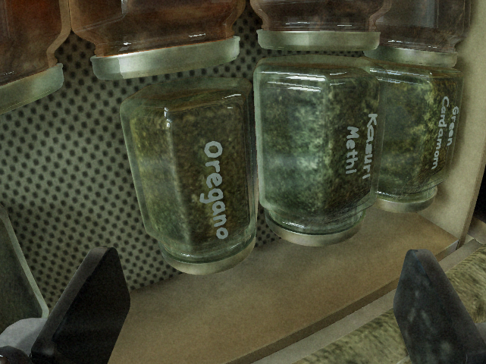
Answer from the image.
Could you estimate how far the spice jar at (186,152) is from the fingertips of the gripper (mm)? Just the number.
61
What's the approach distance from the fingertips to the point at (74,116) (mm)? Just the number.
81
Operator question: is the point at (74,116) to the gripper's left in this view? (Y/N)
Y
lateral offset of the point at (54,209) from the gripper fingers (mm)?
119 to the left
